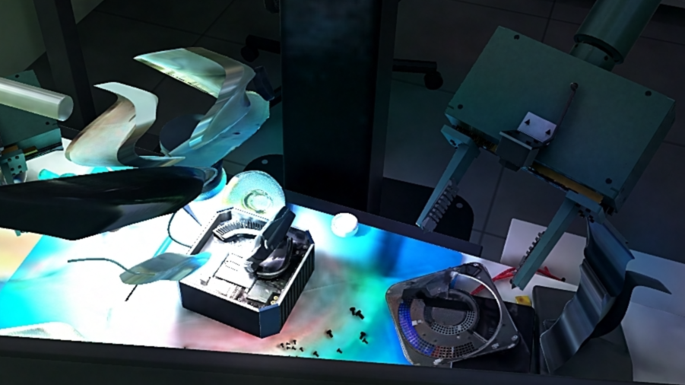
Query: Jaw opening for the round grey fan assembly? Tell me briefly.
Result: 115 mm
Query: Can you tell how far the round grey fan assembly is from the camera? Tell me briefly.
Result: About 831 mm.
